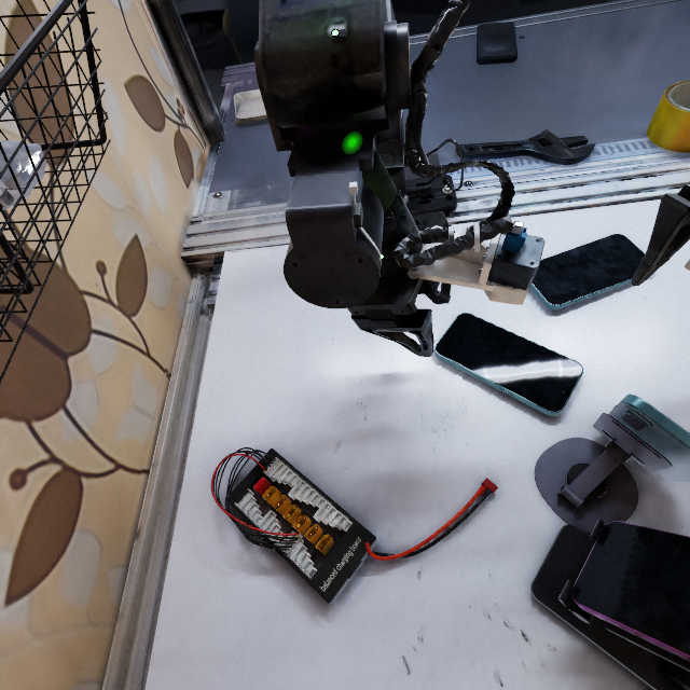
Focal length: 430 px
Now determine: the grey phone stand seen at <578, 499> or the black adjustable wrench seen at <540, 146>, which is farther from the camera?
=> black adjustable wrench
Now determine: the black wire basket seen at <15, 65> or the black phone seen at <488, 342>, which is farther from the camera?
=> black phone
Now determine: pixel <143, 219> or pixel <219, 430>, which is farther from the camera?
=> pixel <143, 219>
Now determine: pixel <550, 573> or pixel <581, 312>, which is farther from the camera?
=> pixel <581, 312>
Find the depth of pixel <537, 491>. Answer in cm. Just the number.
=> 40.0
